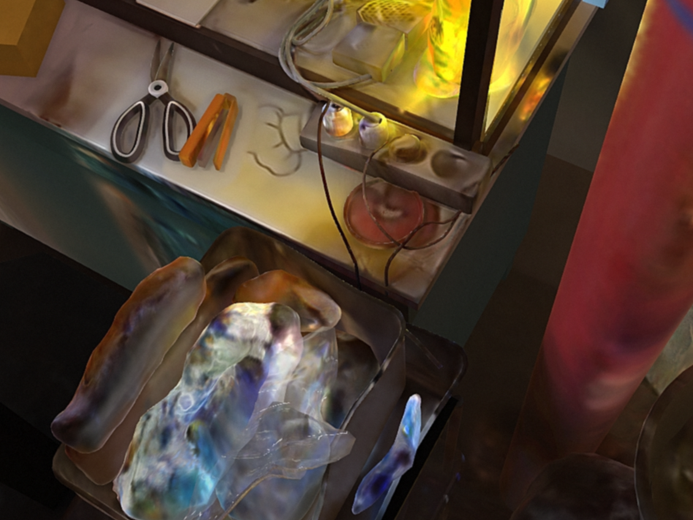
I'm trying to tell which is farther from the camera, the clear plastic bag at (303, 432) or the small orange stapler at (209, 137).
The small orange stapler.

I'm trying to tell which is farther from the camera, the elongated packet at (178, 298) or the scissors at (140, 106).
The scissors.

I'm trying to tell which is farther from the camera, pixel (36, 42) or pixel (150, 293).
Pixel (36, 42).

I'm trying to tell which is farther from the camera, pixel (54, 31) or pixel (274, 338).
Pixel (54, 31).

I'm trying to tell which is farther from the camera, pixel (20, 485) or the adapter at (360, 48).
Pixel (20, 485).

